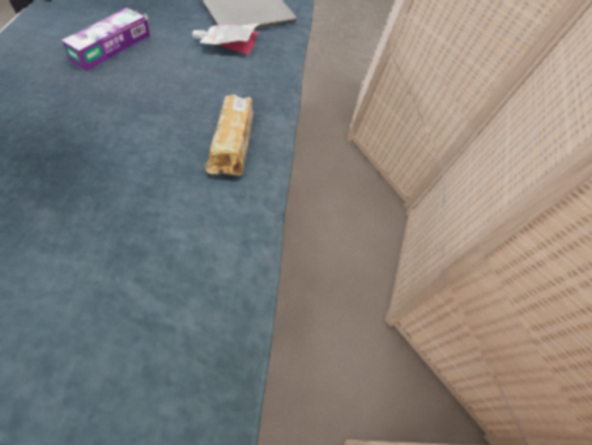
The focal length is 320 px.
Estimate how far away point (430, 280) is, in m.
0.956
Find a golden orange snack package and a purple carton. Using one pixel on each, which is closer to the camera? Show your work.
Golden orange snack package: pixel (239, 119), depth ≈ 59.1 cm
Purple carton: pixel (89, 50), depth ≈ 67.4 cm
Compare the depths: 59.1 < 67.4
Answer: golden orange snack package
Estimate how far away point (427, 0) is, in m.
1.062
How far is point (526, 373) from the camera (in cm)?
81.7
